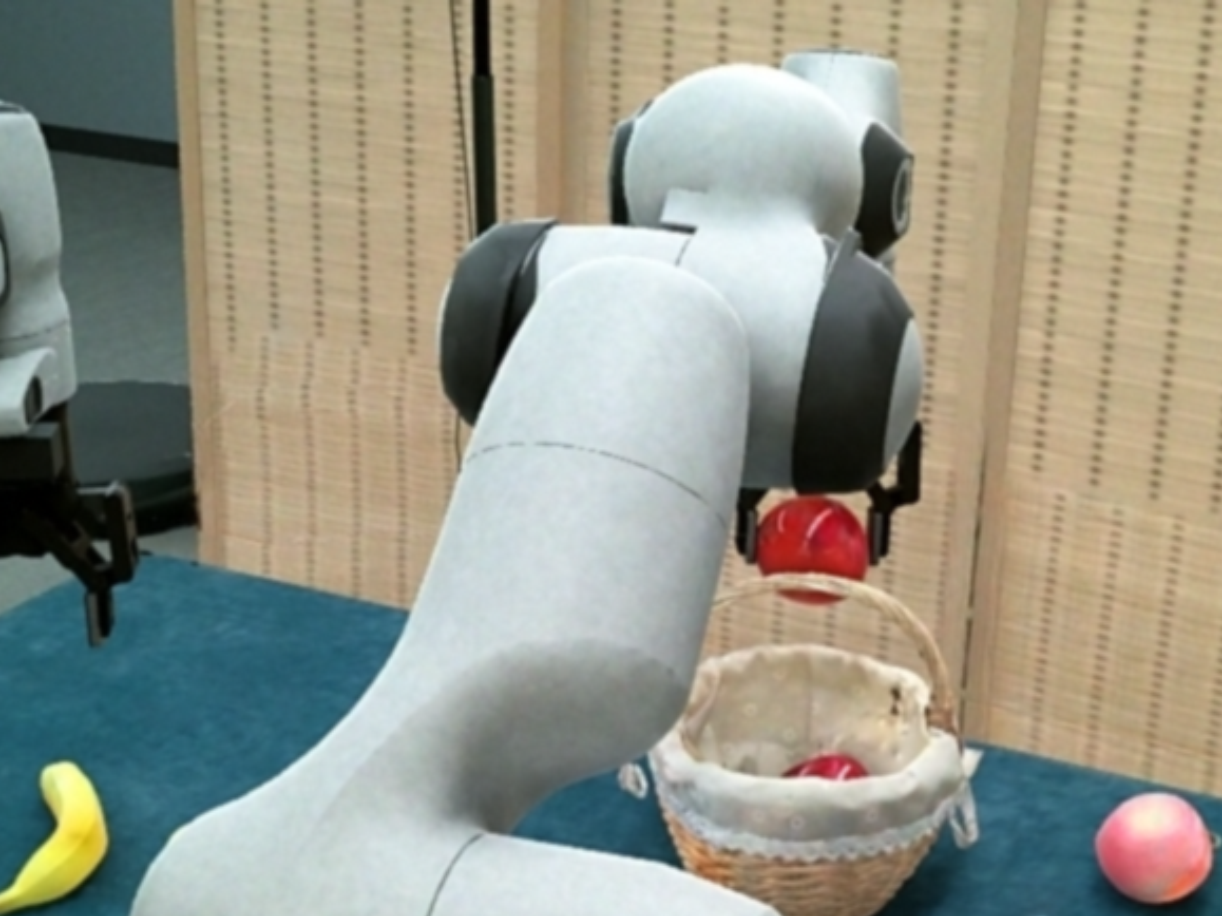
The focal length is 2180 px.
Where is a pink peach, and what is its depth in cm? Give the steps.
Location: (1132, 853)
Edge pixels: (1116, 810), (1194, 888)
Apparent span = √((1194 - 1116)² + (888 - 810)²) = 110 px
Real span ≈ 7.2 cm
Distance = focal length × real span / apparent span = 2180 × 7.2 / 110 = 142.7 cm
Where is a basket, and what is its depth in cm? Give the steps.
Location: (836, 862)
Edge pixels: (735, 582), (877, 911)
Apparent span = √((877 - 735)² + (911 - 582)²) = 358 px
Real span ≈ 23.9 cm
Distance = focal length × real span / apparent span = 2180 × 23.9 / 358 = 145.5 cm
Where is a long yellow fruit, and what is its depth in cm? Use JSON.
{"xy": [77, 796], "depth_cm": 154.0}
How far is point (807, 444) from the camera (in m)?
0.932
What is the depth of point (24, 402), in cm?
123.7
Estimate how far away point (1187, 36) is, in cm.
196.5
